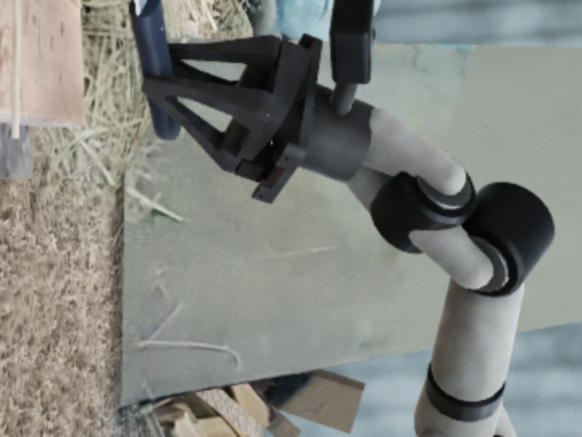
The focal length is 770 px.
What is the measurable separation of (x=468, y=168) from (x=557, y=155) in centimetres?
17.1

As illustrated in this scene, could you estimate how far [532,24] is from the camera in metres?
2.094

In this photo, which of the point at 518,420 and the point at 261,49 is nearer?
the point at 261,49

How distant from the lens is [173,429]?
1.154m

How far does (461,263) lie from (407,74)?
2.623 feet

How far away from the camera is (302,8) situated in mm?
2083

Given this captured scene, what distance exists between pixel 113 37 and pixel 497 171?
640 millimetres

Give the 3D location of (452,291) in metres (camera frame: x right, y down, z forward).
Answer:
(0.118, 0.053, 0.556)

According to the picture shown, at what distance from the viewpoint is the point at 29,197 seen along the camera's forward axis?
880mm

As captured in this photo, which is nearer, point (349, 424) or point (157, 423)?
point (157, 423)

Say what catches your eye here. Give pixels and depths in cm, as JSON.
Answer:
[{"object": "steel knife", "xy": [150, 57], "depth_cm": 46.4}, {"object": "thin light stick", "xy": [15, 97], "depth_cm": 34.4}]

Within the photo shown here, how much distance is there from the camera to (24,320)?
0.850 m

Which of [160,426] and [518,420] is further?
[518,420]

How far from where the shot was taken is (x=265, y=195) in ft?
1.641

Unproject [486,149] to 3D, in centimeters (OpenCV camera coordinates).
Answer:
(32.3, -11.5, 125.7)

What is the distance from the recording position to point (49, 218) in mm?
924

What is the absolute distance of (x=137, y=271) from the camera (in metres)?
1.086

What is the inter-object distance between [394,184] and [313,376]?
34.03 inches
